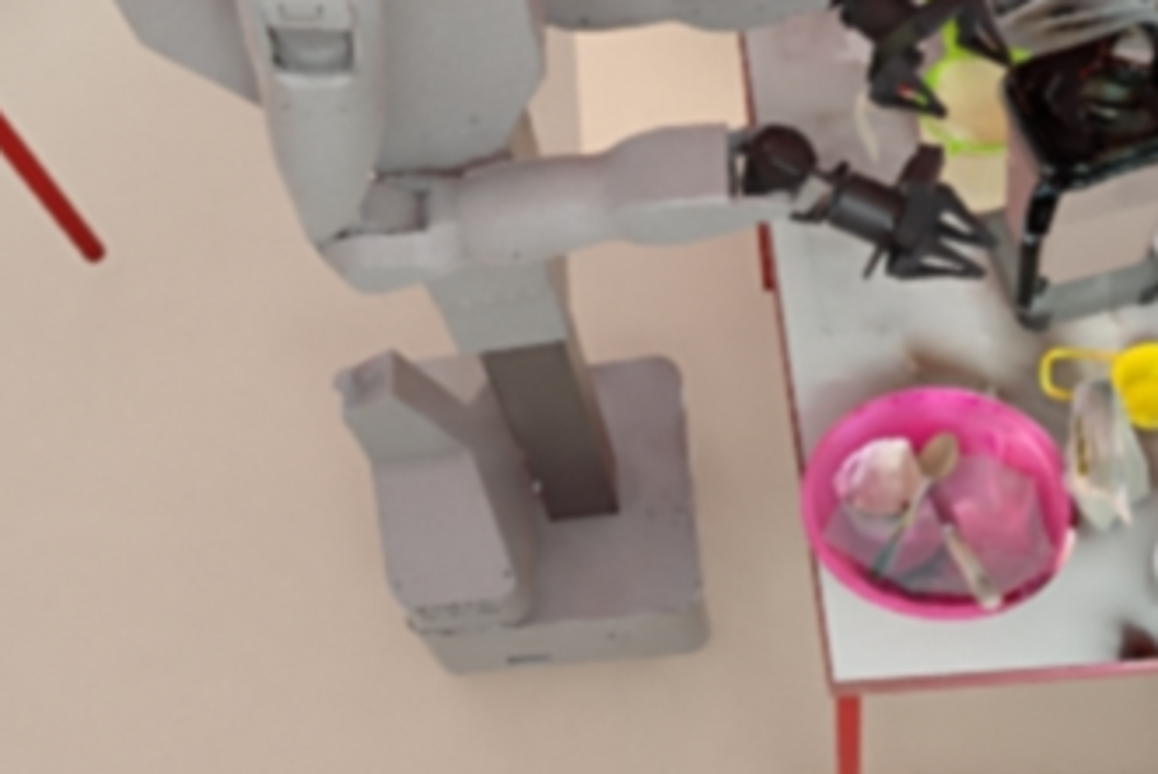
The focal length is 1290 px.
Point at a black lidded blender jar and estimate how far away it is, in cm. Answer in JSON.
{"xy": [1054, 271], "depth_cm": 130.8}
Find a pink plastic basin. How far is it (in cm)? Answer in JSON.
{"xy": [977, 429], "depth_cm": 125.7}
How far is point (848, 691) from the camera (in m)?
1.250
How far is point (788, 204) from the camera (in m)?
1.244
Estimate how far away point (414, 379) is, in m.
1.970
